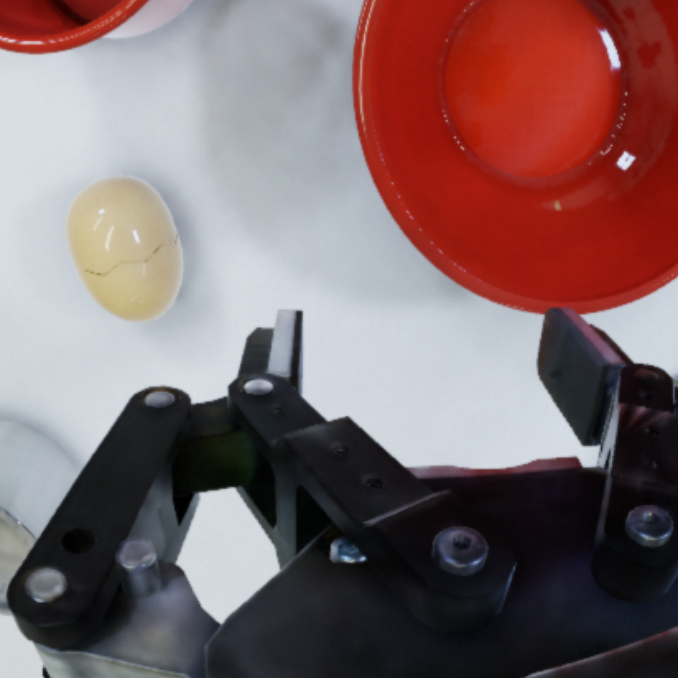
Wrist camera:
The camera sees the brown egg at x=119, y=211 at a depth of 0.21 meters.
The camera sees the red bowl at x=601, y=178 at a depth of 0.24 meters.
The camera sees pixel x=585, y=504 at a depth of 0.09 meters.
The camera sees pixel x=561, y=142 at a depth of 0.24 meters.
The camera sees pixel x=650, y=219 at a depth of 0.22 meters.
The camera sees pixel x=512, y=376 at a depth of 0.29 meters.
